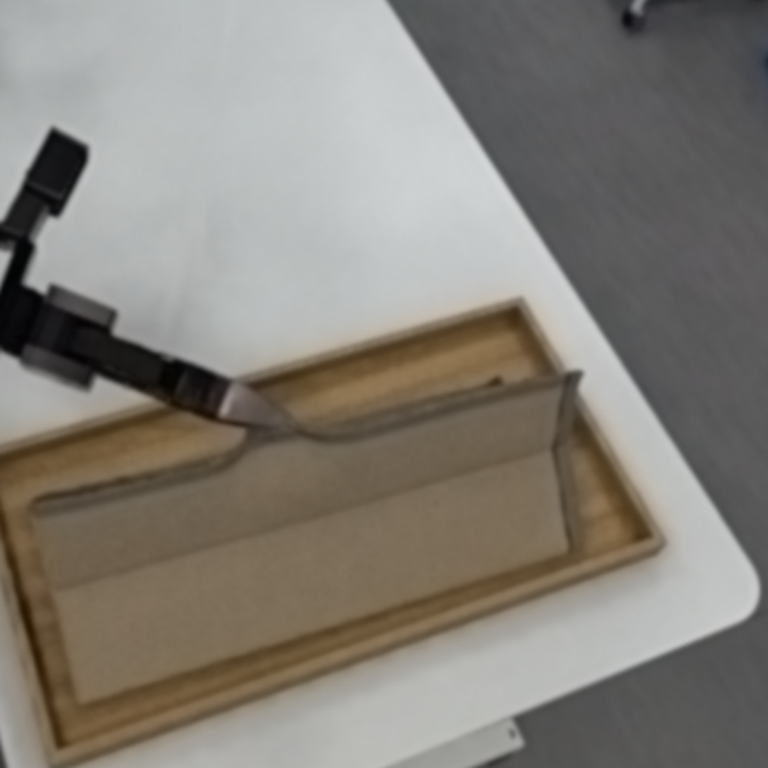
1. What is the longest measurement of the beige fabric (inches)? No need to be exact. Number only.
16
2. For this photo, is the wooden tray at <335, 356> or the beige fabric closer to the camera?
beige fabric
